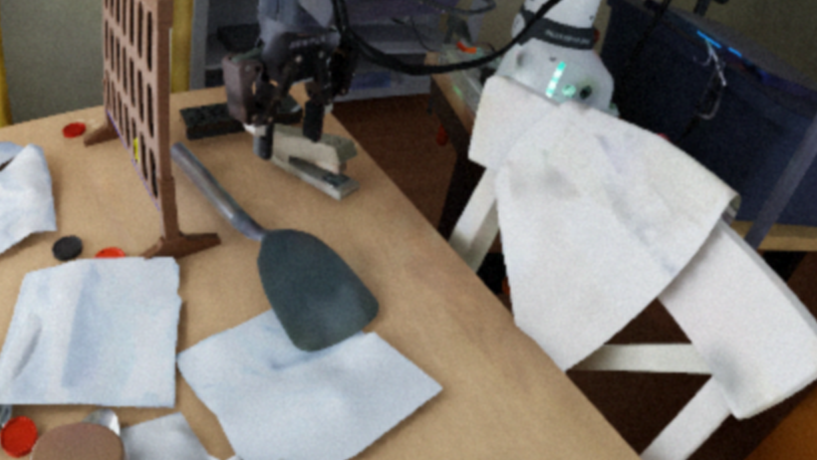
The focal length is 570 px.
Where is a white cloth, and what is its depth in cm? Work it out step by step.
Location: (604, 259)
Opposite edges: (510, 293), (667, 140)
Apparent span = sqrt((667 - 510)**2 + (293 - 140)**2) = 219 px
Physical span ~ 20.7 cm
Distance from the camera = focal length * physical span / apparent span = 570 * 20.7 / 219 = 53.9 cm
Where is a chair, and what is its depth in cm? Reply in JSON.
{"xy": [712, 291], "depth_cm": 45.9}
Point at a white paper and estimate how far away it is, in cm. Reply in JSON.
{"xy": [321, 419], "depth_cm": 38.9}
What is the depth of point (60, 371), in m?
0.348
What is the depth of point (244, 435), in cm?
36.4
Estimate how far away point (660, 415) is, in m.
1.539
